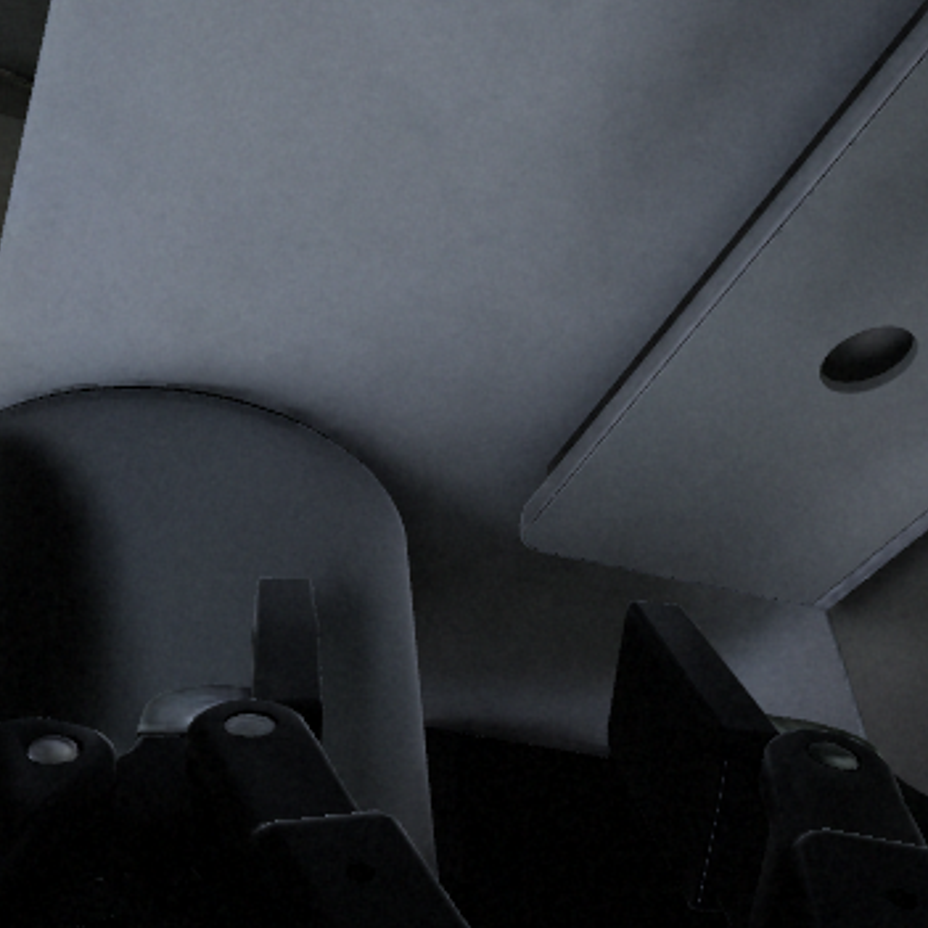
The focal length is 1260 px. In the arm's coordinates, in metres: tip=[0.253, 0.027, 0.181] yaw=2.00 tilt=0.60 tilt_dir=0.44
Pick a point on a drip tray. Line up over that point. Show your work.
Drip tray: pixel (768, 220)
Spot straight below the gripper: (406, 85)
Offset right in the image ≈ 0.072 m
Offset up in the image ≈ -0.012 m
Image right, in the arm's axes = (cos(yaw), sin(yaw)) = (cos(2.00), sin(2.00)) = (-0.416, 0.909)
Image up, in the arm's axes = (-sin(yaw), cos(yaw)) = (-0.909, -0.416)
Move = offset right × image right + offset up × image up = 0.072 × (-0.416, 0.909) + (-0.012) × (-0.909, -0.416) = (-0.019, 0.070) m
Goal = tip + move = (0.253, 0.027) + (-0.019, 0.070) = (0.234, 0.097) m
Length of the move = √((-0.019)² + 0.070²) = 0.073 m
Lined up already (within 0.02 m)? 0.073 ≥ 0.02, so no
